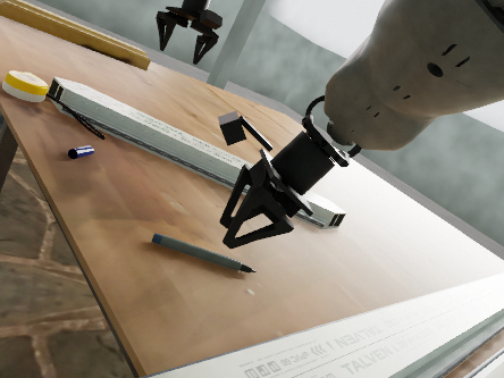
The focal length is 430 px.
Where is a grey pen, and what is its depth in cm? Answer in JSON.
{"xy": [183, 245], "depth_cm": 50.7}
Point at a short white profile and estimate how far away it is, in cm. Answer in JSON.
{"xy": [126, 125], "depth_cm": 77.4}
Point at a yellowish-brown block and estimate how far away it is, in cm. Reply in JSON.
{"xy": [72, 34], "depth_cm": 129.4}
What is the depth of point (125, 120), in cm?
77.1
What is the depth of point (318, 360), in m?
0.388
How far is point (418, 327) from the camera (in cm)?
56.1
